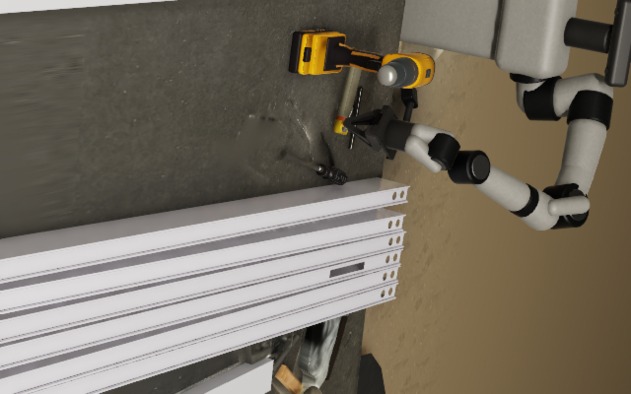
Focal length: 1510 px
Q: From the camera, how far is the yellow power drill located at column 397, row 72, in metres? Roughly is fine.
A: 2.6m from the camera.
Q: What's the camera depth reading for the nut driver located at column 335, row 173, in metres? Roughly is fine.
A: I'd say 3.0m.
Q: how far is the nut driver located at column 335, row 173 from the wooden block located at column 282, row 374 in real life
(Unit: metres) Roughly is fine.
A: I get 0.4m.
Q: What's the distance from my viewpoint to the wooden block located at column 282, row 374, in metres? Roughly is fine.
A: 3.0m.
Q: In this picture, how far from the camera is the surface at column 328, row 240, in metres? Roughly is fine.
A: Around 2.9m.
